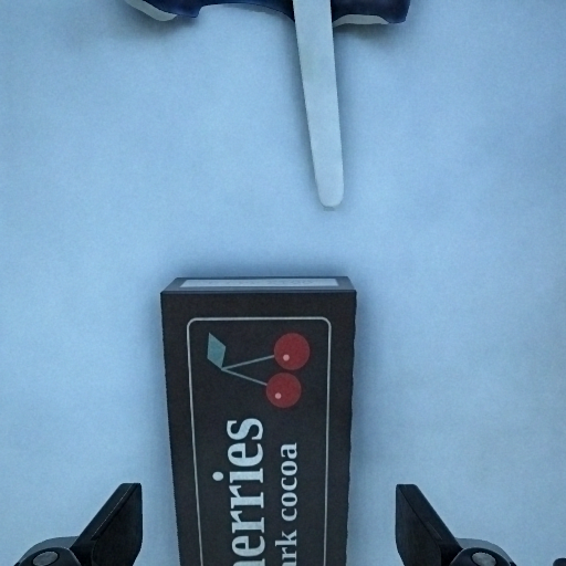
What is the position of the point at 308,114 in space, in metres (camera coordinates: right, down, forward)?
(0.008, -0.054, 0.138)

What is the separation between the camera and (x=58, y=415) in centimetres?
16.9

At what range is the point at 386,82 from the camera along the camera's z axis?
14.1cm

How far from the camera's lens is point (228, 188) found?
0.487ft

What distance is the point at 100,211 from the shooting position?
0.149 metres

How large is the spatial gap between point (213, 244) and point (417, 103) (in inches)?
3.26

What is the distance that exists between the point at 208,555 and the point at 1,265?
130 mm

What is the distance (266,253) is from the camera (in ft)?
0.507

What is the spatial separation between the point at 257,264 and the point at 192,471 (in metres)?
0.077

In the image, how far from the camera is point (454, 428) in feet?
0.573

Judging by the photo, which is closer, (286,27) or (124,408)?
(286,27)

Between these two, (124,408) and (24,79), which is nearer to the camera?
(24,79)

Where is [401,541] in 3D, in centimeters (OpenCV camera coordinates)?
(3.7, 8.1, 13.6)

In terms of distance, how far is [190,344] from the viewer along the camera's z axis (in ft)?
0.464

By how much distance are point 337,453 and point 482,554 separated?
0.193ft

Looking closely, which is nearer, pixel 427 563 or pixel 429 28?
pixel 427 563

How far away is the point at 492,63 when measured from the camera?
140mm
